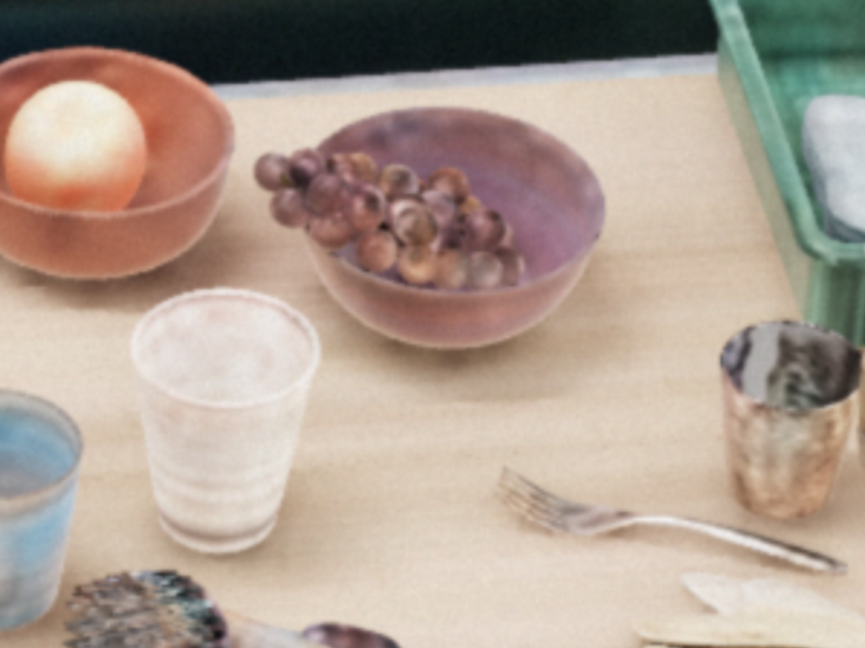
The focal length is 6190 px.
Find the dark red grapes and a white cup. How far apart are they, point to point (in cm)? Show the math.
Dark red grapes: pixel (302, 198), depth ~ 302.8 cm
White cup: pixel (253, 351), depth ~ 295.7 cm
Gap in the image plane ~ 7.8 cm
Depth gap = 302.8 - 295.7 = 7.1 cm
Straight-line distance = sqrt(gap in the image plane**2 + depth gap**2) = sqrt(7.8**2 + 7.1**2) = 10.5 cm
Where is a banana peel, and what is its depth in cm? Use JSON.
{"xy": [825, 626], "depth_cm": 290.9}
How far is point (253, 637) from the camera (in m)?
2.86
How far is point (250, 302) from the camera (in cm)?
294.4
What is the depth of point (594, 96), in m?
3.26
